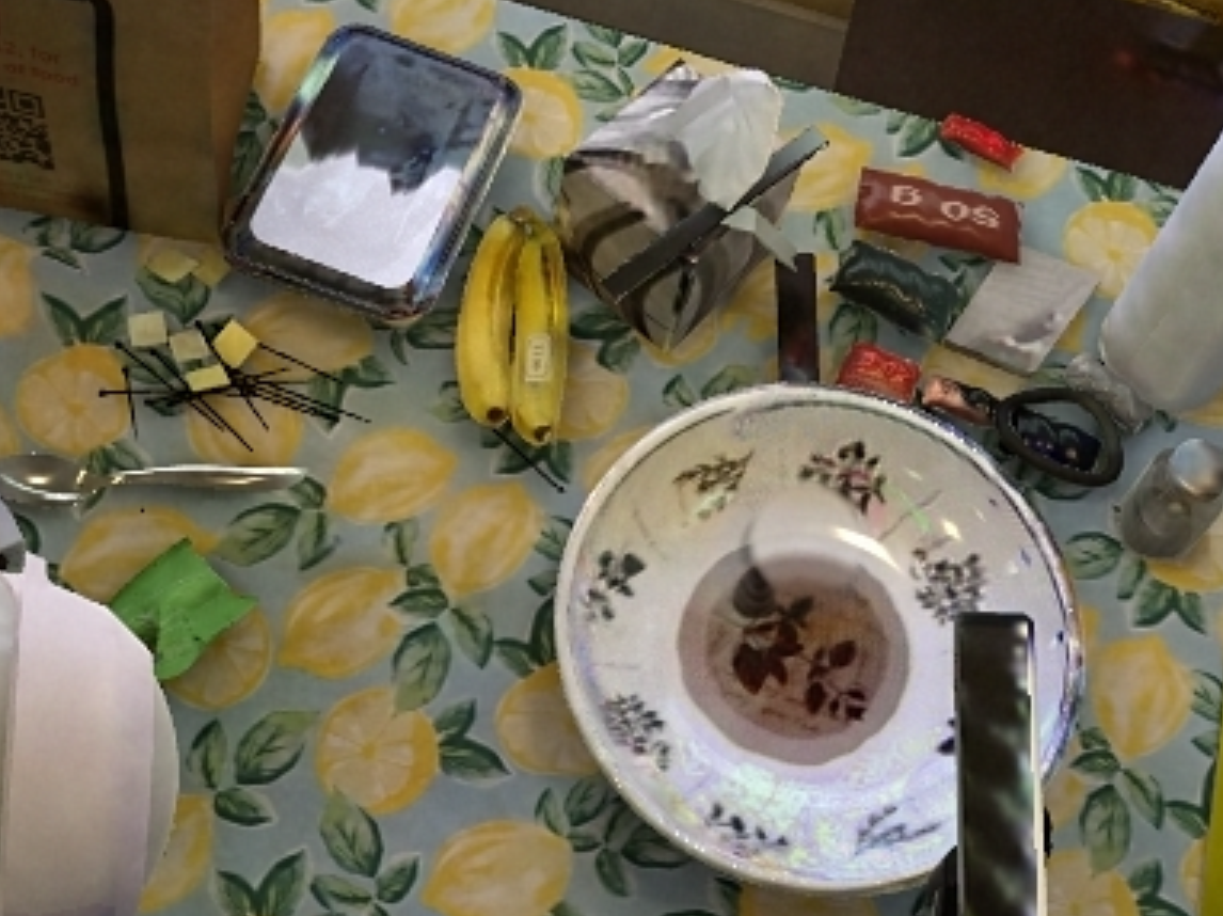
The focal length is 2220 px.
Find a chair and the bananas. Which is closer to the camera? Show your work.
Chair: pixel (949, 49), depth ≈ 207.9 cm
Bananas: pixel (542, 283), depth ≈ 151.1 cm
Comparison: 151.1 < 207.9
Answer: bananas
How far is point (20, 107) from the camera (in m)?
1.417
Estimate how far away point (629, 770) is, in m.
1.342
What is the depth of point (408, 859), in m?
1.343
